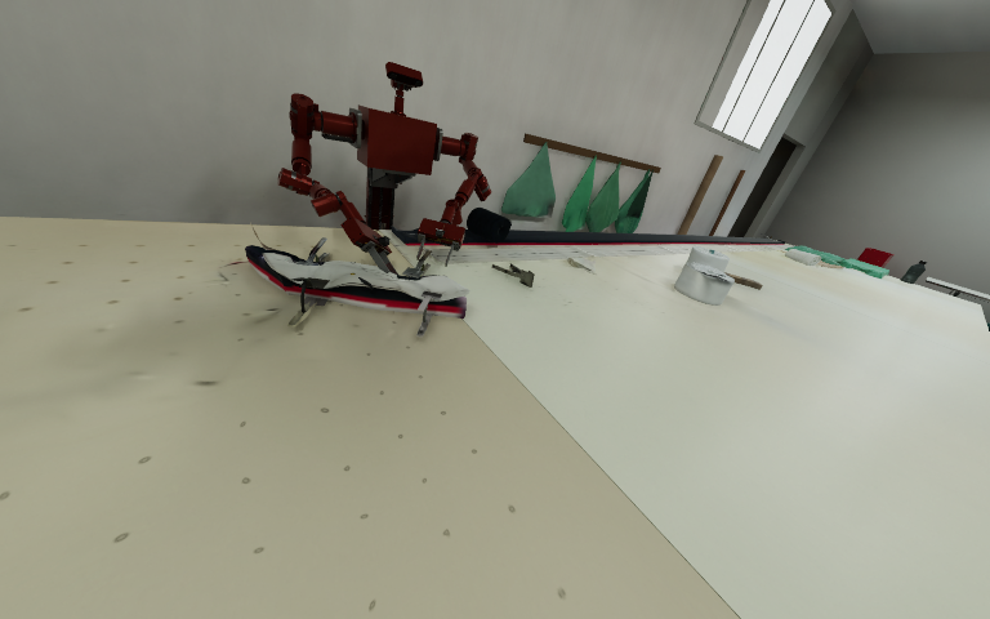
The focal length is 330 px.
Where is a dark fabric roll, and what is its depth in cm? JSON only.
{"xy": [490, 222], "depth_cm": 148.5}
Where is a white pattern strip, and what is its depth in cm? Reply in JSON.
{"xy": [578, 250], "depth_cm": 183.7}
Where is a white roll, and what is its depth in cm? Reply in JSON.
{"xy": [689, 285], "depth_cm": 152.7}
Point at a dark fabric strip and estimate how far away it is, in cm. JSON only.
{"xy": [557, 235], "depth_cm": 195.5}
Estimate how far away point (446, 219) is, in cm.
127.0
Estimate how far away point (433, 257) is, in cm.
127.1
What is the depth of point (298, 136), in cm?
130.3
